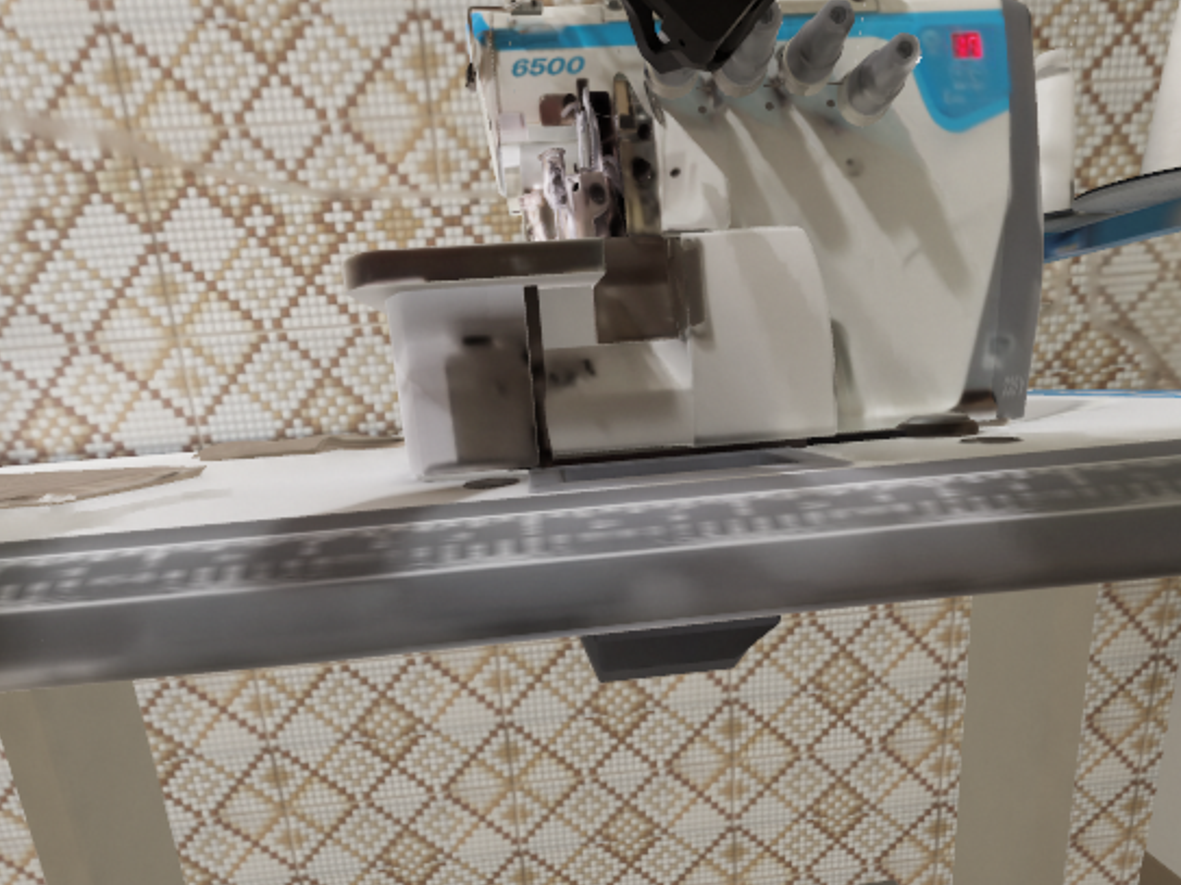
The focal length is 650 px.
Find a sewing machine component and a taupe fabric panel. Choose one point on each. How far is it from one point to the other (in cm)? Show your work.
Sewing machine component: at (442, 355), depth ~ 30.6 cm
Taupe fabric panel: at (146, 481), depth ~ 38.4 cm
Gap across the image ~ 20.0 cm
Depth gap = 38.4 - 30.6 = 7.8 cm
Distance = sqrt(gap across the image**2 + depth gap**2) = sqrt(20.0**2 + 7.8**2) = 21.5 cm
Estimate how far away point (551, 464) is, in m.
0.33
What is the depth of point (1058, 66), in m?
0.52
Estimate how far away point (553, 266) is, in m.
0.28
